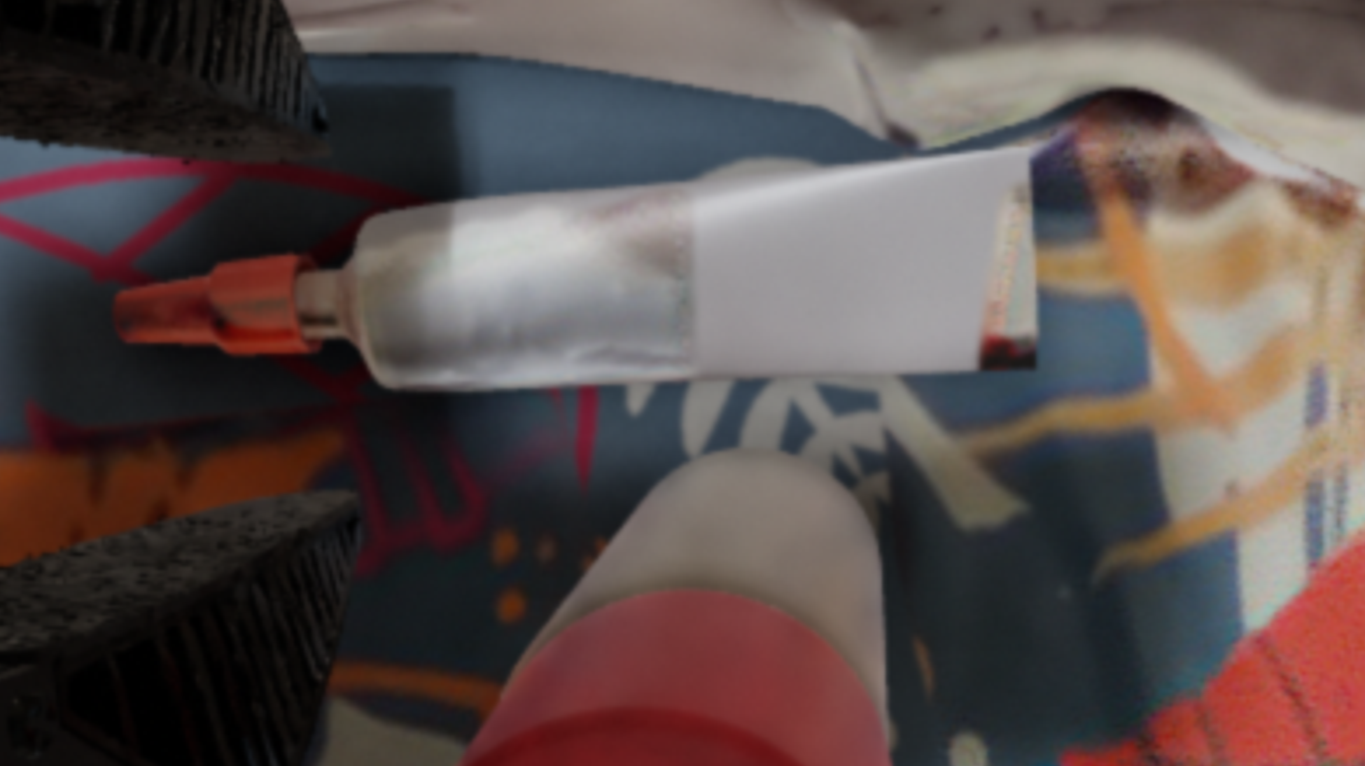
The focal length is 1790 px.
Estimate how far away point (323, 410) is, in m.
0.257
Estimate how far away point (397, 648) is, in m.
0.261
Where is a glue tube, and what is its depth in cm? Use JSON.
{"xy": [687, 313], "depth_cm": 24.4}
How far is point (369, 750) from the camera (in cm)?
26.3
